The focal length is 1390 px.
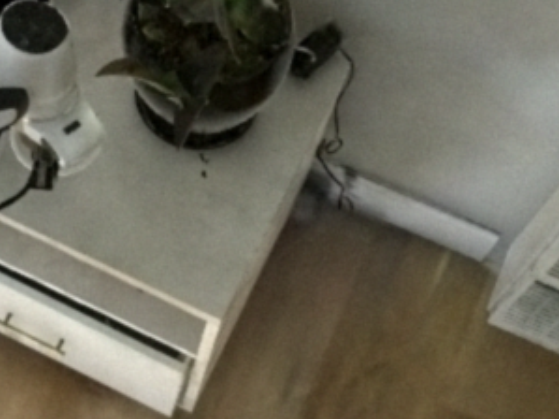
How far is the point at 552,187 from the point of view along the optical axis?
93.10 inches

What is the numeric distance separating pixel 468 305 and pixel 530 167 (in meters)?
0.400

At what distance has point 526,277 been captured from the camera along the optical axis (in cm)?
231.7

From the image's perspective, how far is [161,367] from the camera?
7.017 ft

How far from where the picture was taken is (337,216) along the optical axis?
2.675m

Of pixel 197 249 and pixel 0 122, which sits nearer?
pixel 0 122

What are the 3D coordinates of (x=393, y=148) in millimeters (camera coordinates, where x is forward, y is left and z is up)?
(2457, -198, 105)

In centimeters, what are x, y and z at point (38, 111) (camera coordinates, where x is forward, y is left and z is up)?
(155.2, 27.0, 11.0)

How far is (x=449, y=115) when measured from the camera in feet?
7.513

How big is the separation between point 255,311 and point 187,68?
3.314 feet

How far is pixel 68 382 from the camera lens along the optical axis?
247.5 cm

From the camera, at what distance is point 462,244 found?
2.645 m

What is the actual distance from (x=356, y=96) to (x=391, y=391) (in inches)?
22.30

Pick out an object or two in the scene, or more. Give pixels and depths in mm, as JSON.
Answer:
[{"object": "black power adapter", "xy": [335, 34], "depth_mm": 2089}, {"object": "plant", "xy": [197, 64], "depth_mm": 1646}]

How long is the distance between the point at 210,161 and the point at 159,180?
3.12 inches

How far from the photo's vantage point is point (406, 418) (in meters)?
2.539
